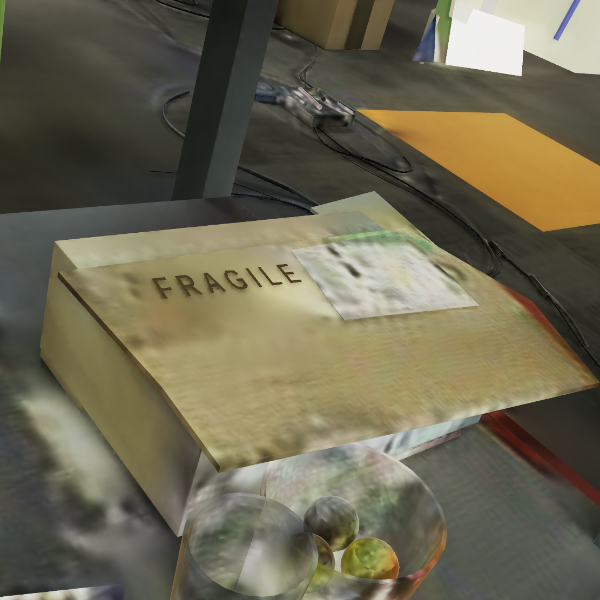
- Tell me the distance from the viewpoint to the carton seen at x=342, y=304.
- Approximately 69.2 centimeters
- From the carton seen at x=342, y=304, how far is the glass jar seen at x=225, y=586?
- Approximately 24.7 centimeters
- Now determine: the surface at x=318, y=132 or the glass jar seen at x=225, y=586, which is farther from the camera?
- The surface at x=318, y=132
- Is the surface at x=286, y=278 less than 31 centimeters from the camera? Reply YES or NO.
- NO
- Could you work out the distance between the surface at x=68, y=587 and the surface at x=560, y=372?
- Approximately 41.8 centimeters
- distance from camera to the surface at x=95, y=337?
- Approximately 63.7 centimeters
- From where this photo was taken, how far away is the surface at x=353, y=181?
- Approximately 167.7 centimeters
